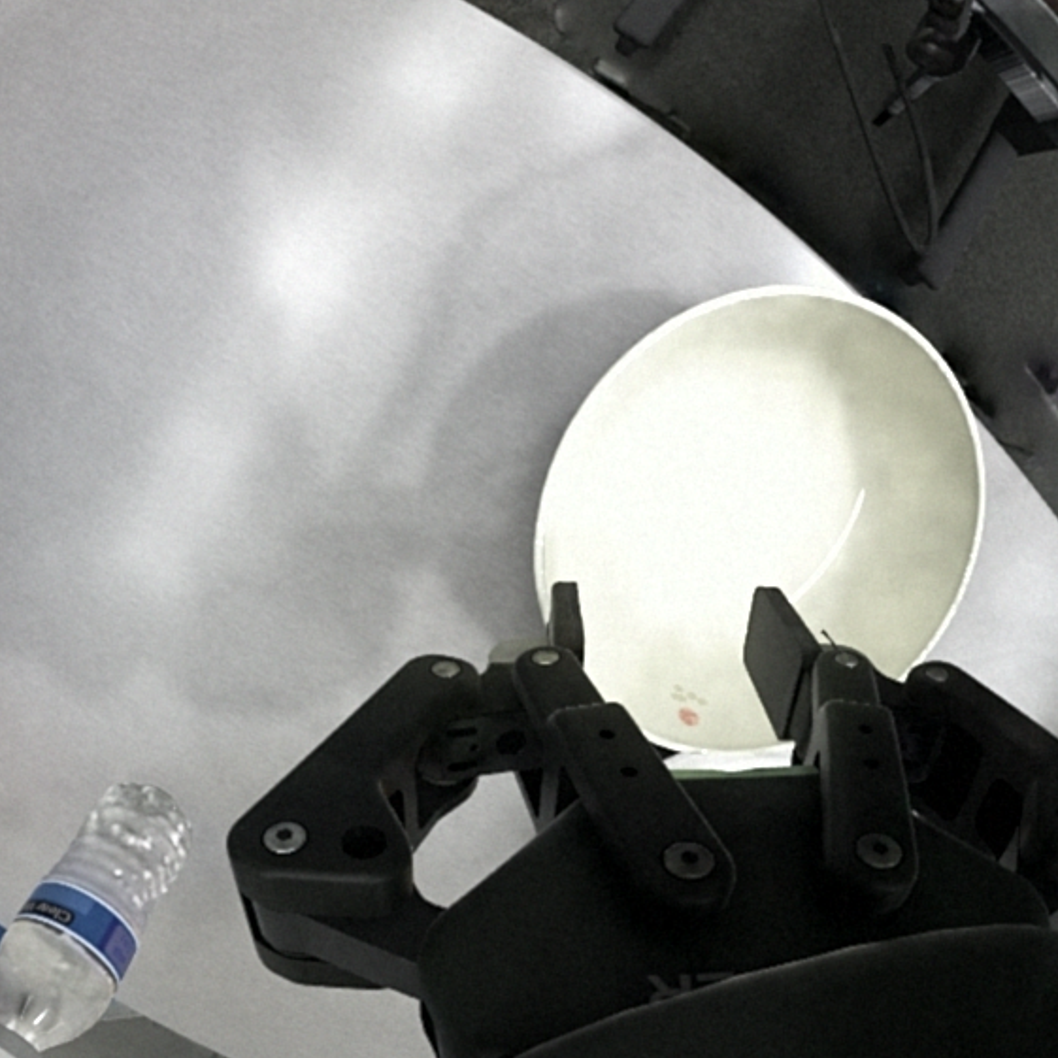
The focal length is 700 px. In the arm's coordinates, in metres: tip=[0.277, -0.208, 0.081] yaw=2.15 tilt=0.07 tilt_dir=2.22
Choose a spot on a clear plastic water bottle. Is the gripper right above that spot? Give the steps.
Clear plastic water bottle: at (125, 859)
Where the gripper would land: (606, 490)
Offset right in the picture ≈ -0.234 m
Offset up in the picture ≈ -0.193 m
Picture right, in the arm's axes = (cos(yaw), sin(yaw)) = (cos(2.15), sin(2.15)) = (-0.547, 0.837)
Picture up, in the arm's axes = (-sin(yaw), cos(yaw)) = (-0.837, -0.547)
Move = offset right × picture right + offset up × picture up = -0.234 × (-0.547, 0.837) + (-0.193) × (-0.837, -0.547) = (0.290, -0.090) m
Target = tip + move = (0.277, -0.208) + (0.290, -0.090) = (0.567, -0.298) m
Distance to move = √(0.290² + (-0.090)²) = 0.304 m
Lined up (within 0.02 m)? 0.304 ≥ 0.02, so no
